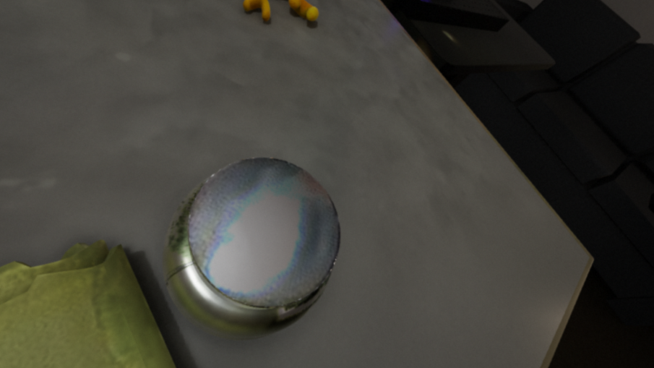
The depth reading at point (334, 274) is 16.5 centimeters.
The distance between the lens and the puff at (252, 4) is 24.9 centimeters.
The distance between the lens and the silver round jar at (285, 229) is 9.8 centimeters.
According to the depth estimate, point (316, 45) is 27.8 centimeters from the camera.
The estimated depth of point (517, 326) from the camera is 21.5 centimeters.
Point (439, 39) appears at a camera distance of 55.0 centimeters.
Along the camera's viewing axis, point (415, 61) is 36.7 centimeters out.
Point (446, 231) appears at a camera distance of 23.0 centimeters.
